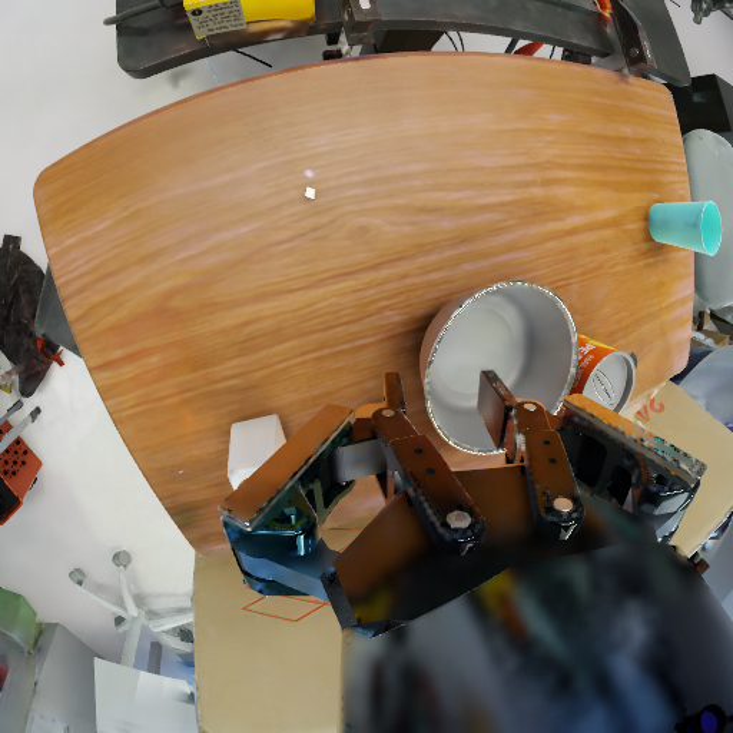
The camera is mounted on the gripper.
[request] Between the teal cup located at [664, 219] and the spot at pixel [73, 486], which is further from where the shot was taken?
[reply] The spot at pixel [73, 486]
[request] Work out how much farther the spot at pixel [92, 554] lies from the camera than the spot at pixel [440, 713] does. Use inches.
[reply] About 42.5in
[request] How far does the camera sit from the spot at pixel [80, 464] in inches?
[reply] About 38.5in
[request] Which is farther from the spot the photo was taken from, the spot at pixel [647, 271] or the spot at pixel [496, 80]?
[reply] The spot at pixel [647, 271]
